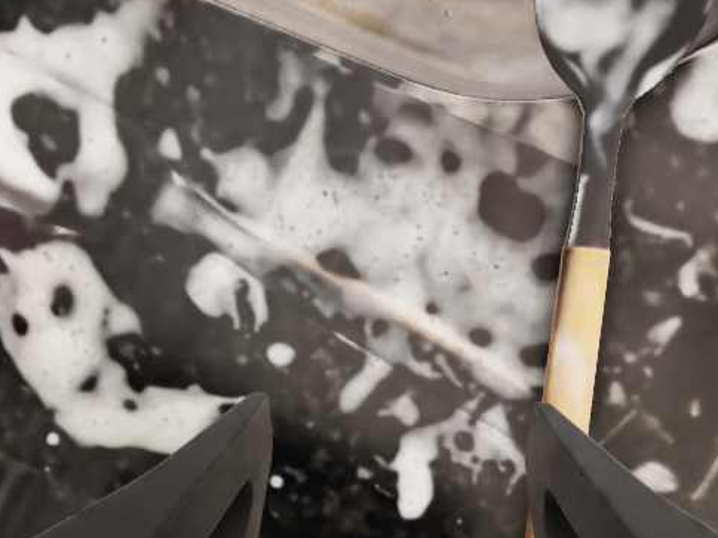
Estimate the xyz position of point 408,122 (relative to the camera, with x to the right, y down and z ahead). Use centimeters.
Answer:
(2.0, -5.9, 24.9)

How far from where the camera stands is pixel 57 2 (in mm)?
268

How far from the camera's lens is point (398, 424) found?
0.935 feet

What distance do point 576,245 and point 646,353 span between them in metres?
0.059

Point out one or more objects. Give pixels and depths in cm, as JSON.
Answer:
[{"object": "spatula", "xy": [650, 11], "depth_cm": 20.5}]

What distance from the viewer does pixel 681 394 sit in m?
0.253

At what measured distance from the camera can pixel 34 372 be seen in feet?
1.055

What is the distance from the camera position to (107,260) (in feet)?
0.970

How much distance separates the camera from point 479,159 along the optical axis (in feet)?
0.808

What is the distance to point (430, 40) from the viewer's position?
377 mm

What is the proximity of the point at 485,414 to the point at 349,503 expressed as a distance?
8.2cm

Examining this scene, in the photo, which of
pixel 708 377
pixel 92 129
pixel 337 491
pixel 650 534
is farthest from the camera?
pixel 337 491

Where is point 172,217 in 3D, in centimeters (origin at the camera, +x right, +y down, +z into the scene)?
(-8.3, -2.3, 28.3)

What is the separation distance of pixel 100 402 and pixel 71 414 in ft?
0.060

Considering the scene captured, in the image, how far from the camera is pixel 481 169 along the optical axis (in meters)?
0.247

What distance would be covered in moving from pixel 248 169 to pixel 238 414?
18.3 cm

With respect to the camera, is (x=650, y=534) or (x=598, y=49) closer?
(x=650, y=534)

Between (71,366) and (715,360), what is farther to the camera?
(71,366)
